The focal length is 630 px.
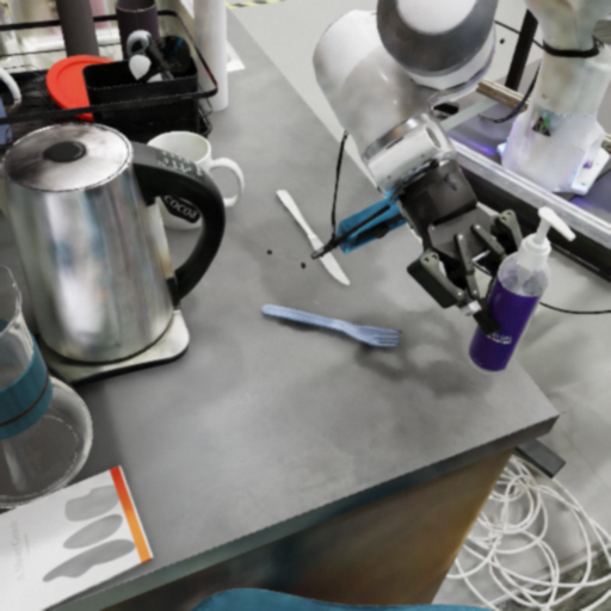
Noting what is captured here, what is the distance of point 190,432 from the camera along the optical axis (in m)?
0.665

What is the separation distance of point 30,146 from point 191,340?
27.6 cm

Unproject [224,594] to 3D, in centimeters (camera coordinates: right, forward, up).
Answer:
(-8.2, 64.4, -29.4)

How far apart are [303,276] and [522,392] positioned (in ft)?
1.008

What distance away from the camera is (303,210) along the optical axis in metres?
0.935

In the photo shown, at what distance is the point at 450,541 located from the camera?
0.925m

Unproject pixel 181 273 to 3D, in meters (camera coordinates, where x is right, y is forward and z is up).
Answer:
(-0.143, 0.734, 0.037)

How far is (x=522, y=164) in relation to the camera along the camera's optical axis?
1124mm

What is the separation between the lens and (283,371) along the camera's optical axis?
72.6 centimetres

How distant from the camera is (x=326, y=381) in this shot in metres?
0.720

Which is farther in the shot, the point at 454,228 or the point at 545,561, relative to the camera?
the point at 545,561

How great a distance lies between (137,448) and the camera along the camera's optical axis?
649mm

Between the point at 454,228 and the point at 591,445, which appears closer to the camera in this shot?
the point at 454,228

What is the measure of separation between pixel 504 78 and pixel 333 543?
4.017ft

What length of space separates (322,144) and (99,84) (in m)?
0.362

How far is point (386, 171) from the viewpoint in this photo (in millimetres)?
586

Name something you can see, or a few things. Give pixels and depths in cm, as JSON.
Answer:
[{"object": "purple bottle", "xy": [525, 284], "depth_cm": 58.4}, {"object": "silver kettle", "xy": [86, 304], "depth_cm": 63.6}, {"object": "black dish rack", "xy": [125, 104], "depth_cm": 88.2}, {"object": "black utensil holder", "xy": [105, 85], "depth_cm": 91.0}]
